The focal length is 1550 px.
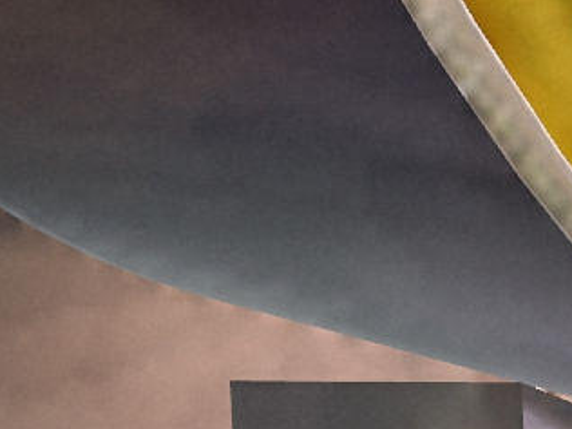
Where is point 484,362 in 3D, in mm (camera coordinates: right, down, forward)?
(15, 11, 114)

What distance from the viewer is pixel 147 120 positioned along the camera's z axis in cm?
9.8

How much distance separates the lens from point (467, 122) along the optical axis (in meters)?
0.073

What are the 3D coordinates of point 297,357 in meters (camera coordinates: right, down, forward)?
(0.002, 0.024, 0.264)

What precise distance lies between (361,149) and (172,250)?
0.146ft

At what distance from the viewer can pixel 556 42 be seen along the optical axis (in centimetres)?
16.7

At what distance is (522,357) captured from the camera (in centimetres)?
10.4

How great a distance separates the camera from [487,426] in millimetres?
95

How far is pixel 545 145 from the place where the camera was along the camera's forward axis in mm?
71

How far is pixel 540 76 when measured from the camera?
0.169 meters

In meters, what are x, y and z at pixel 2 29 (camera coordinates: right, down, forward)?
(-0.018, -0.012, 0.101)

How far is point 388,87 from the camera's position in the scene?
0.247ft

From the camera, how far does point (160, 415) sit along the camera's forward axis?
24.6 cm
